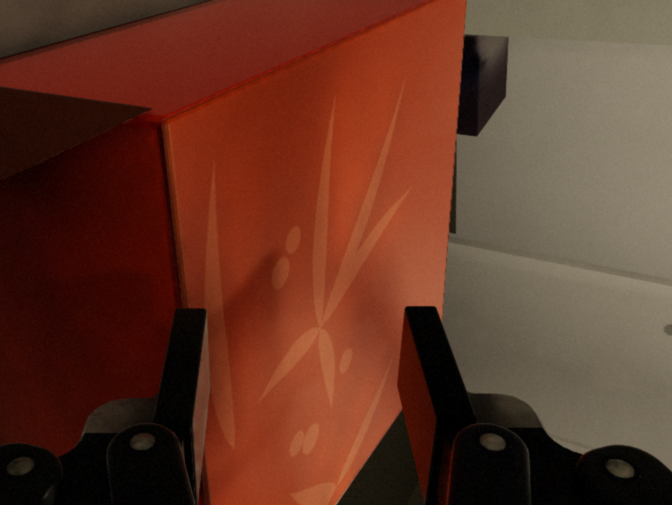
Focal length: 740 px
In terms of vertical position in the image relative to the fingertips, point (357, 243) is further up.
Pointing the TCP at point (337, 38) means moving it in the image up.
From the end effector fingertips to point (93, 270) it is 0.070 meters.
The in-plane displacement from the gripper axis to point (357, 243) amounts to 0.027 meters right and 0.029 meters down.
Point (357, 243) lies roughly 0.118 meters from the fingertips.
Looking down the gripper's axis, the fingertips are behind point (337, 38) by 0.103 meters.
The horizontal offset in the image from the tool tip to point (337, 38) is 0.015 meters right.
